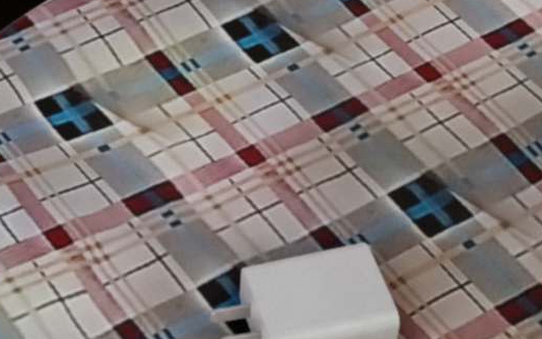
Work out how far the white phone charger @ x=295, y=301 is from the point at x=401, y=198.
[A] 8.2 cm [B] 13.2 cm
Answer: A
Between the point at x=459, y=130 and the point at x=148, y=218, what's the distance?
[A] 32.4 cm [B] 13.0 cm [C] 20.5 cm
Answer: B
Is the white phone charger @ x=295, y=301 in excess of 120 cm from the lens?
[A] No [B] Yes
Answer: A
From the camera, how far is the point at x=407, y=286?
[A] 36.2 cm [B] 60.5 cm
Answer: B
